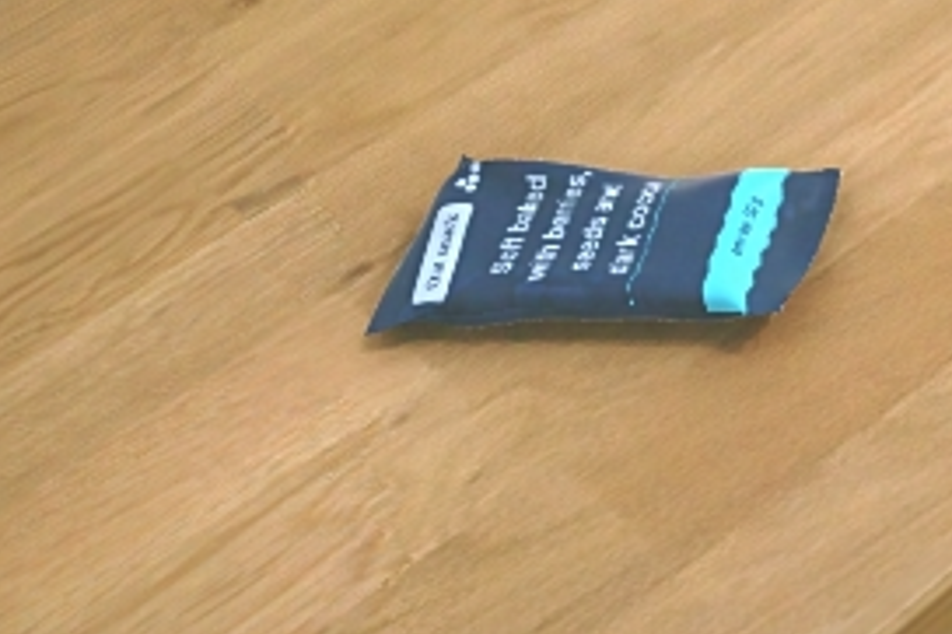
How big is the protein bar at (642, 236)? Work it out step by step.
Physical size ≈ 11.2 cm
Opposite edges: (409, 245), (825, 229)
Apparent size = √((825 - 409)² + (245 - 229)²) = 416 px
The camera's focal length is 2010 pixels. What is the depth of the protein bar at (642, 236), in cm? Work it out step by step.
Depth = focal length · physical size / apparent size = 2010 · 11.2 / 416 = 54.1 cm
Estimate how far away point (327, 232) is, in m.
0.580
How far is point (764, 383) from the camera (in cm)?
49.7
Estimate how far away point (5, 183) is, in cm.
63.3
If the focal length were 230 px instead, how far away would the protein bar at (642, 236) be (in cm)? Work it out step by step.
Depth = focal length · physical size / apparent size = 230 · 11.2 / 416 = 6.2 cm
